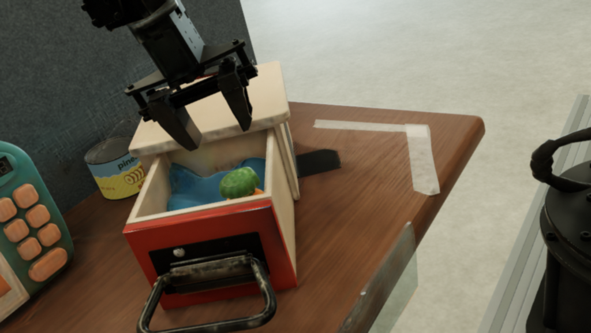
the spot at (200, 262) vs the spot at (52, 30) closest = spot at (200, 262)
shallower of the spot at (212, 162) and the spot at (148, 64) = spot at (212, 162)
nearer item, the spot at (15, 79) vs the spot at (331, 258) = spot at (331, 258)
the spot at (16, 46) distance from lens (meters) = 0.503
